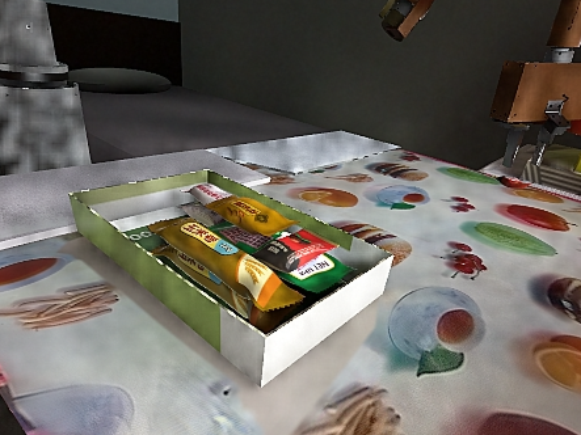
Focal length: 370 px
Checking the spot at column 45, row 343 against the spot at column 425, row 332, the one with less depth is the spot at column 45, row 343.
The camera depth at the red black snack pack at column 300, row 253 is 27.5 cm.
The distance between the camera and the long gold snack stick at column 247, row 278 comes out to 24.2 cm.
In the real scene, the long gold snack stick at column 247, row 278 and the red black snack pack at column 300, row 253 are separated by 5.1 cm, point to point.
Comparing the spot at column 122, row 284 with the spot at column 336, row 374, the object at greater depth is the spot at column 122, row 284.
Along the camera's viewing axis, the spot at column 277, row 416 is 19.6 cm out.
